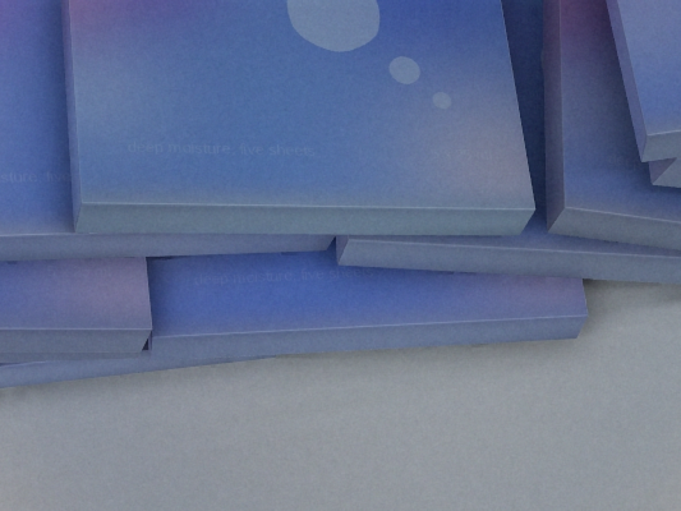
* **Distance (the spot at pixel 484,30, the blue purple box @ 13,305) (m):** 0.177
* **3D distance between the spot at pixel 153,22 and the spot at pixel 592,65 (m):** 0.143
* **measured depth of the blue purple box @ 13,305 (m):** 0.647
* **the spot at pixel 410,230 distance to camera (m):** 0.663
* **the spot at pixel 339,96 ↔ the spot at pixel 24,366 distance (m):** 0.140
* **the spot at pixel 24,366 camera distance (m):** 0.696
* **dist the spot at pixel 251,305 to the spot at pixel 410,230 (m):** 0.058
